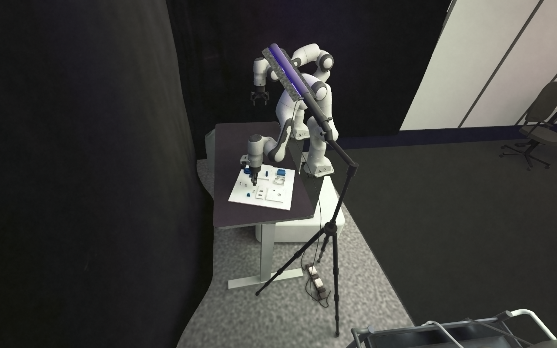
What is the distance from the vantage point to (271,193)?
4.641 ft

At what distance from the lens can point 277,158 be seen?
120.5cm

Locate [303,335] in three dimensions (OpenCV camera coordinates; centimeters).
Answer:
(17.4, 114.6, 156.6)

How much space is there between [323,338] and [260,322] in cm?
45.5

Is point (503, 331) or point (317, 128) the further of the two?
point (317, 128)

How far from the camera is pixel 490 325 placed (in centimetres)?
93.8

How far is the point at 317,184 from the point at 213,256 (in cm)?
113.7

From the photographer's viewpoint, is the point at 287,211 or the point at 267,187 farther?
the point at 267,187

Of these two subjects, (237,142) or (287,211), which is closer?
(287,211)

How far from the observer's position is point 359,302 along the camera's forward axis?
1758 mm

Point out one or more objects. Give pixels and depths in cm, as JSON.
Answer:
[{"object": "power strip", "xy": [321, 292], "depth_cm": 175.6}, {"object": "light stand", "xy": [301, 87], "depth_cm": 100.3}]

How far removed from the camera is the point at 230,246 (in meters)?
2.06

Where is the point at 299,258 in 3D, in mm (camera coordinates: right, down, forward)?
(188, 769, 2008)

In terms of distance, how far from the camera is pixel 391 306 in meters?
1.75

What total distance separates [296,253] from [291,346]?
72.7cm

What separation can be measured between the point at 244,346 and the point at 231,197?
1.03 m

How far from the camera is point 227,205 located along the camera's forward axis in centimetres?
133.1

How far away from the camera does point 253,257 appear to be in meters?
1.99
